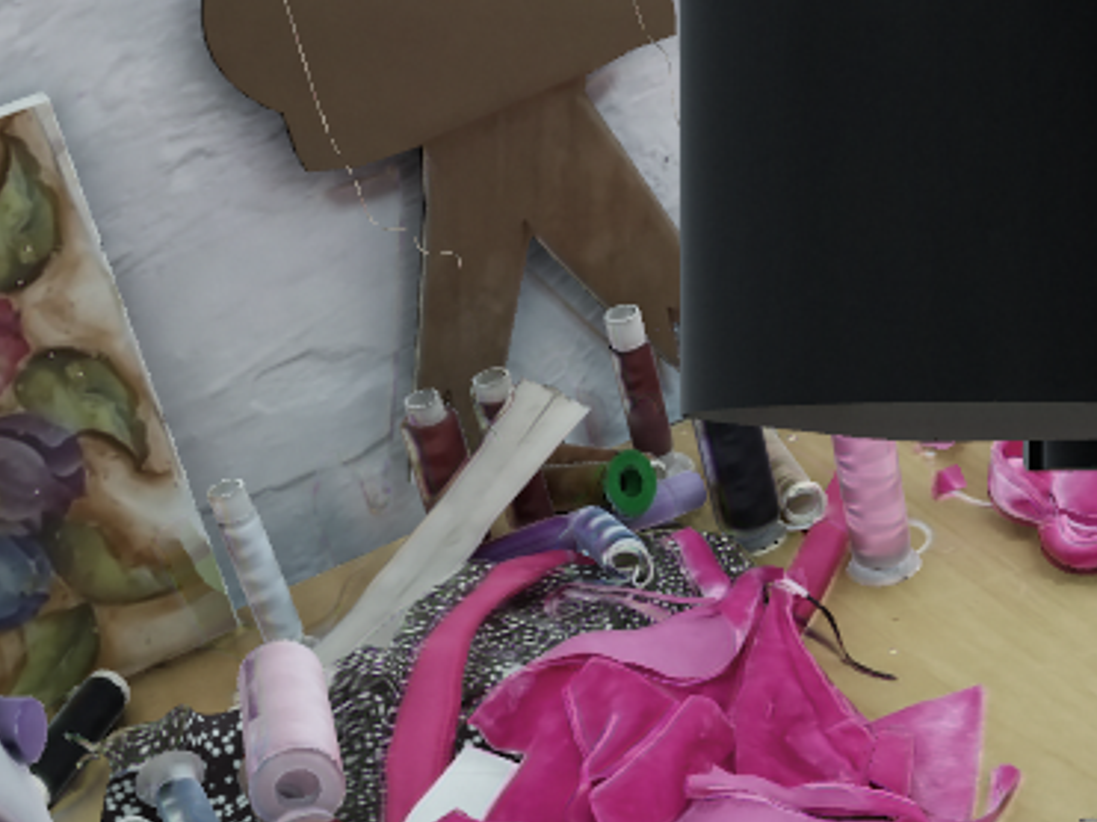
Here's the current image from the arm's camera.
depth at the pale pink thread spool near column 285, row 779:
53.2 cm
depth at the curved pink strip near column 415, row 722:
56.5 cm
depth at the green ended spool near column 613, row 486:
67.4 cm
